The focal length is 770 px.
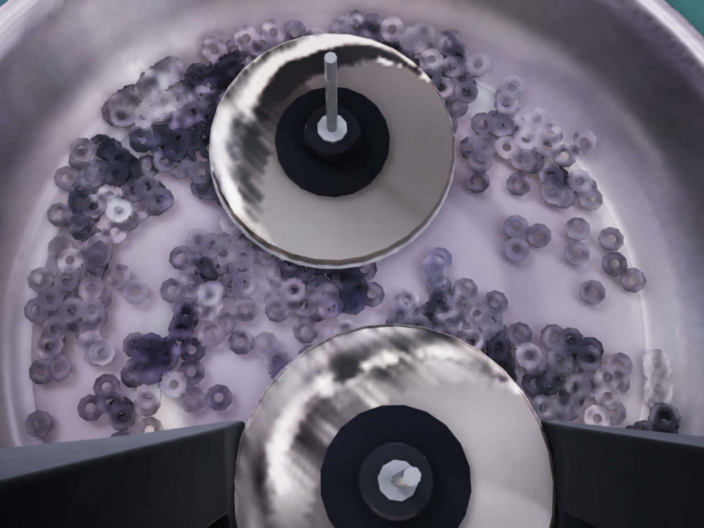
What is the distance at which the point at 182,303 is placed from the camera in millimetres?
119

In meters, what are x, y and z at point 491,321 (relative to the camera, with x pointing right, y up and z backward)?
(0.022, -0.009, -0.119)

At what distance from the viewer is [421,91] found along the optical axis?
0.123 m

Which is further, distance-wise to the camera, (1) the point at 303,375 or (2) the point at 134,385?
(2) the point at 134,385

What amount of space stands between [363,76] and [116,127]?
42mm

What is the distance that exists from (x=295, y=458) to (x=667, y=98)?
0.076 m

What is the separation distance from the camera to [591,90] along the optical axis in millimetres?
124

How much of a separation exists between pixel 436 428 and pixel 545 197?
0.048m

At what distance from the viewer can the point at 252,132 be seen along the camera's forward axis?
0.121 m

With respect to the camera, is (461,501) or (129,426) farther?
(129,426)

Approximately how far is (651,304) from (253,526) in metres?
0.071

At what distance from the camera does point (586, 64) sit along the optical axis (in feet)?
0.401

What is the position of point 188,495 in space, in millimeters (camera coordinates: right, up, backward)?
(-15, -21, -70)

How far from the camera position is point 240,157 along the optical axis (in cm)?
12.0

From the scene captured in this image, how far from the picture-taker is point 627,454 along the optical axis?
70 mm

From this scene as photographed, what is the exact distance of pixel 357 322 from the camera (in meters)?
0.121

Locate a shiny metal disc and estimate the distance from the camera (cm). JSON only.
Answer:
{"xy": [291, 168], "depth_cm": 11.8}
